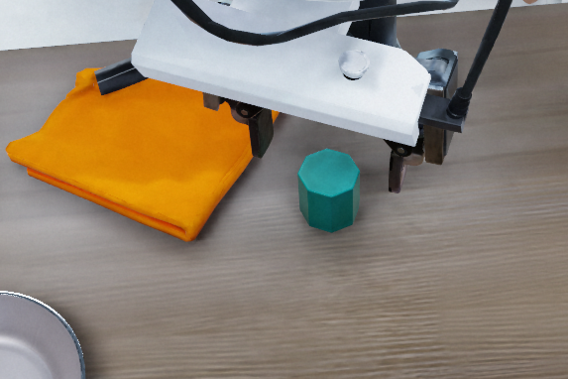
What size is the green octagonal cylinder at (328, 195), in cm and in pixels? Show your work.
Physical size ≈ 5.5 cm
Endpoints: (328, 148), (328, 231)
Apparent size = 231 − 148 = 83 px
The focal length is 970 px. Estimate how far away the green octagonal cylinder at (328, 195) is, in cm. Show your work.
Distance from the camera = focal length × physical size / apparent size = 970 × 5.5 / 83 = 64.3 cm
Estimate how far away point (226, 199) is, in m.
0.67
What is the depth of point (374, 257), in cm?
63.6
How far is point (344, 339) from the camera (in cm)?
60.0
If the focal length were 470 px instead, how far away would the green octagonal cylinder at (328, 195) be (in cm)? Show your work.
Distance from the camera = focal length × physical size / apparent size = 470 × 5.5 / 83 = 31.1 cm
